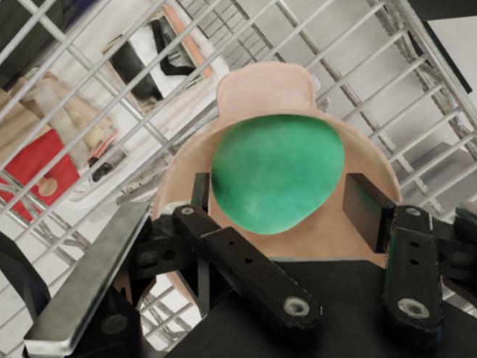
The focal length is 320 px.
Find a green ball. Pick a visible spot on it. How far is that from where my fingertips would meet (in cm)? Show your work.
Where the fingertips would meet: pixel (274, 184), depth ≈ 17.1 cm
Green ball: pixel (269, 174), depth ≈ 13.1 cm
Forward = object depth - fingertip depth = 13.1 - 17.1 = -4.0 cm
Right of the fingertips ≈ -0.9 cm
Down from the fingertips ≈ -0.9 cm
Total distance = √(forward² + right² + down²) = √((-4.0)² + (-0.9)² + (-0.9)²) = 4.2 cm
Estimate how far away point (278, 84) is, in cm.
13.1
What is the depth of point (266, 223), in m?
0.143
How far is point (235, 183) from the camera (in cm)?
14.0
